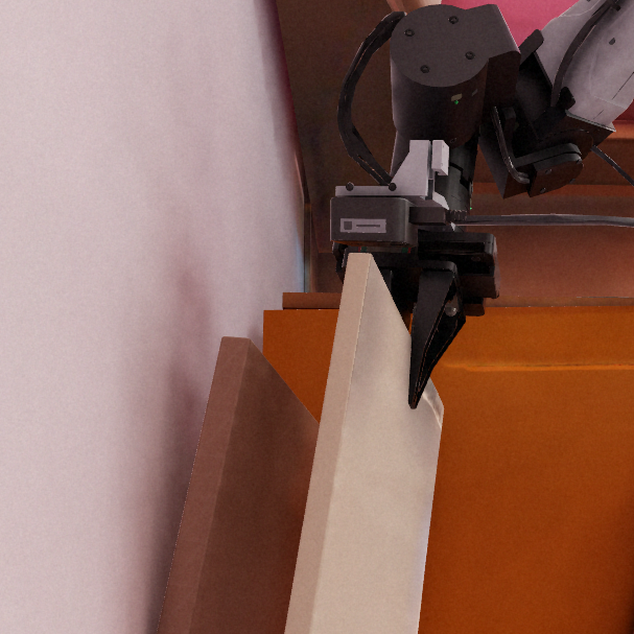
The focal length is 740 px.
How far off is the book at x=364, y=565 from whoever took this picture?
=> 0.361 metres
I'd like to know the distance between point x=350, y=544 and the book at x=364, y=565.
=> 0.031 metres
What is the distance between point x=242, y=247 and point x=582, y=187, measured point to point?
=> 0.962 metres
